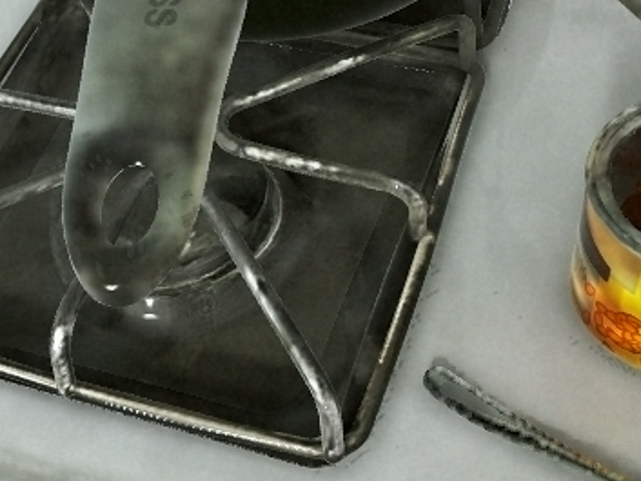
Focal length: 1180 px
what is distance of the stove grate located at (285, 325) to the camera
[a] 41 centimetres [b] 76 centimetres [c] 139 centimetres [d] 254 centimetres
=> a
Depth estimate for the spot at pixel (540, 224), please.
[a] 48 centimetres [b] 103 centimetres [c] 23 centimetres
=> a
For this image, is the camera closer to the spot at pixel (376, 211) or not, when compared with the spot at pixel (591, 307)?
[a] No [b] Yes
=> a
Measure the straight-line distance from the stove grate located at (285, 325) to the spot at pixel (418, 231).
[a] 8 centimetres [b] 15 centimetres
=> a
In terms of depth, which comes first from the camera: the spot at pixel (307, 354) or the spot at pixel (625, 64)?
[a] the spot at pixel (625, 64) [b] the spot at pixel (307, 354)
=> b
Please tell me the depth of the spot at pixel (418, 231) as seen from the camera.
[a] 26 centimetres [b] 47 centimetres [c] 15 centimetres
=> b
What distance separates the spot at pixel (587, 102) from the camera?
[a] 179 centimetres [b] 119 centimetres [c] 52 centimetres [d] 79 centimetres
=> c
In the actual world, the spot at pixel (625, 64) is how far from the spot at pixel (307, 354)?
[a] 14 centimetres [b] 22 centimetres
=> b
